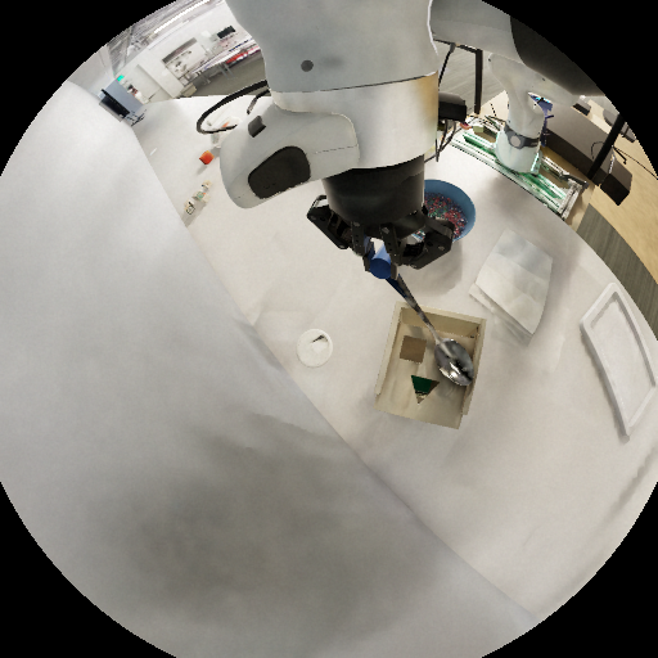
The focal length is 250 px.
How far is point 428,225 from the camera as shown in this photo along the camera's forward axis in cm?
17.5

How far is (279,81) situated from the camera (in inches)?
2.65

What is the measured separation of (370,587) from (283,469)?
17.7 centimetres

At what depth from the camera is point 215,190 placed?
0.792 m

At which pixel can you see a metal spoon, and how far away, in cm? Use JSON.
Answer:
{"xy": [458, 370], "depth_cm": 31.2}

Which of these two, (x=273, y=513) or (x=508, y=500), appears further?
(x=508, y=500)

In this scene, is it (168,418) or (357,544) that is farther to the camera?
(357,544)

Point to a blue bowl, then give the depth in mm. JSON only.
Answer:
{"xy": [471, 211], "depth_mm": 429}

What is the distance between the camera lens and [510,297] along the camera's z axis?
419mm

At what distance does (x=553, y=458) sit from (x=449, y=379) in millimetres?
359

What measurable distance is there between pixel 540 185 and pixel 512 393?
71.6 cm

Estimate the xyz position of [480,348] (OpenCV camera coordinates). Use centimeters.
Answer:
(21.1, 2.8, 30.5)

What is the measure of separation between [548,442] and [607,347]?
0.878 feet

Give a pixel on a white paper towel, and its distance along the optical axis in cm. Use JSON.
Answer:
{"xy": [515, 275], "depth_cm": 42.3}

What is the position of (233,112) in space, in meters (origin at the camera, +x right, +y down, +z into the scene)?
(-0.556, -1.257, 0.987)

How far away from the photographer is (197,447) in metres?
0.187

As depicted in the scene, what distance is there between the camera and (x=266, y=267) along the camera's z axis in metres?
0.620

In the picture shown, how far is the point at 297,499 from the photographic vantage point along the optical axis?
0.230m

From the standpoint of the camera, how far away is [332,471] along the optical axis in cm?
33.7

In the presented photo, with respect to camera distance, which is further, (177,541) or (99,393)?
(99,393)

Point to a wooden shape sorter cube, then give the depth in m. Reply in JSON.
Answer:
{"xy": [414, 351], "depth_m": 0.462}
